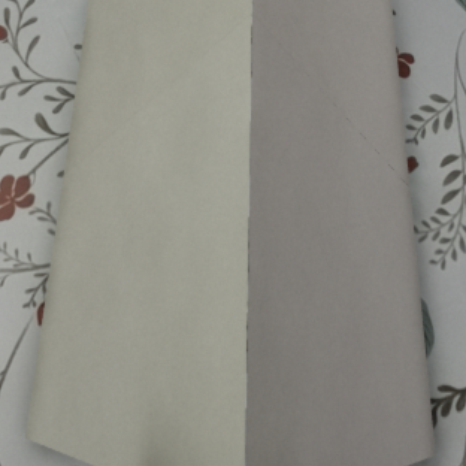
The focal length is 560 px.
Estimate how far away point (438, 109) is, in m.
0.234
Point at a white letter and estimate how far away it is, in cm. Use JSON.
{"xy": [314, 429], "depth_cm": 11.1}
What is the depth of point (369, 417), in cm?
13.9
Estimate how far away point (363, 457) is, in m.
0.131
